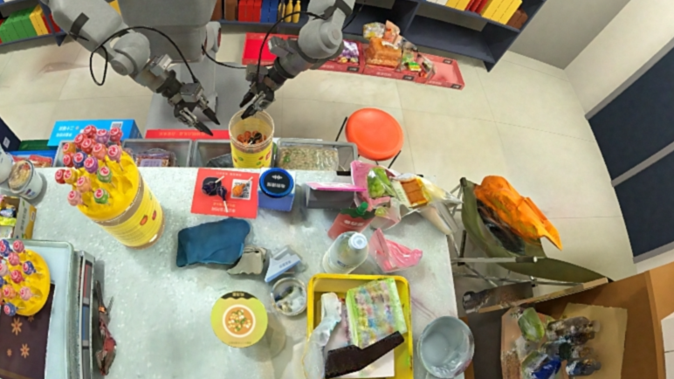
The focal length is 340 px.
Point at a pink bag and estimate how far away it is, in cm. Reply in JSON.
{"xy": [384, 251], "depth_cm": 72.1}
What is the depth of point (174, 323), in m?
0.63
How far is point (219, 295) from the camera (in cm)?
68.5
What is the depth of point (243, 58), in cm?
204.4
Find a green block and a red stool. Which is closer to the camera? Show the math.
Green block: pixel (377, 321), depth: about 62.1 cm
Red stool: pixel (382, 128), depth: about 159.7 cm
Comparison: 62.1 < 159.7
Closer to the camera: green block
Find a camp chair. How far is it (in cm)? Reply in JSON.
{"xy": [512, 238], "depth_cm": 158.6}
